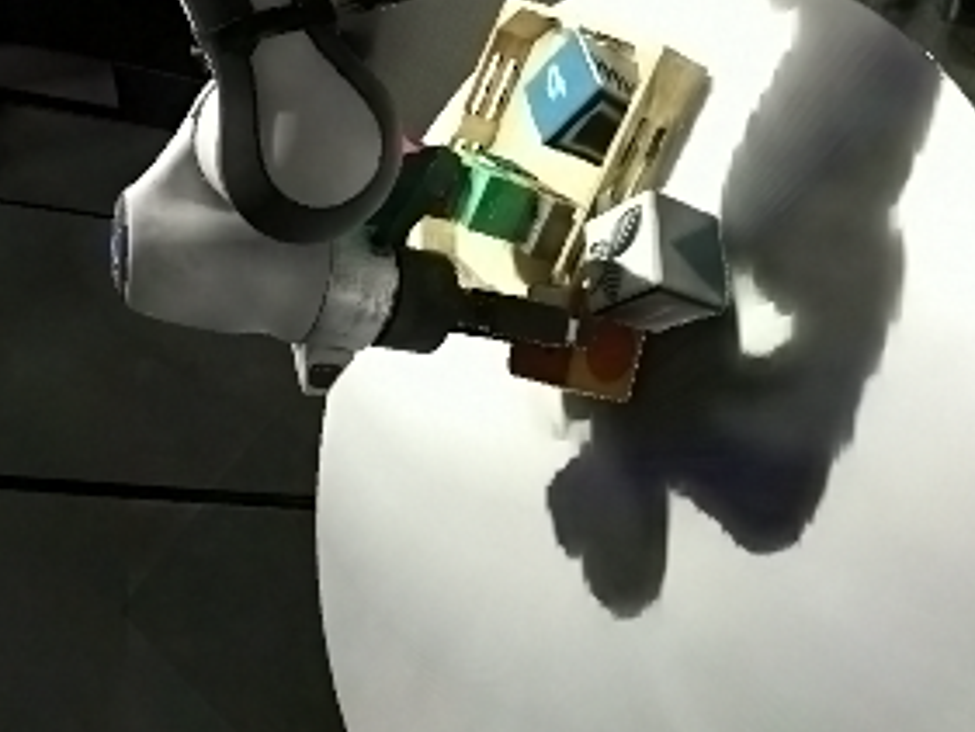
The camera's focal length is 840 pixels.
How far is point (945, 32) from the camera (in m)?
1.110
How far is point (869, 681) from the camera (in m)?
0.478
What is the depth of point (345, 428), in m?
1.149
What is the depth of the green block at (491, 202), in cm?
74.8
